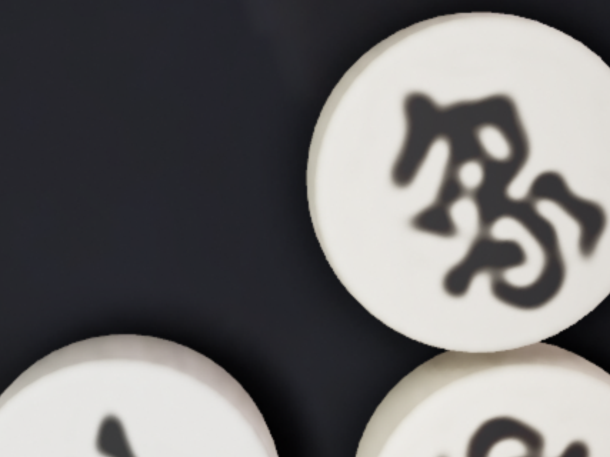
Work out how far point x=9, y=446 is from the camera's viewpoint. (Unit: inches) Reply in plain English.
Point x=9, y=446 lies at roughly 4.6 in from the camera.
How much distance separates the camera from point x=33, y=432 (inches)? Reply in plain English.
In camera coordinates, point x=33, y=432 has a depth of 4.6 in.
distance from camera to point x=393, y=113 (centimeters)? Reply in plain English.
Point x=393, y=113 sits 11.5 cm from the camera.
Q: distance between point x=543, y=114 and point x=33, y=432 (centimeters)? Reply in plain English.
Measured in 3D, the distance from point x=543, y=114 to point x=33, y=432 is 4.7 cm.
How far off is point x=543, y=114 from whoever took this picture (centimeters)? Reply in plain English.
The camera is separated from point x=543, y=114 by 11.6 cm.
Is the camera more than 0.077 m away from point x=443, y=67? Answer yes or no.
yes
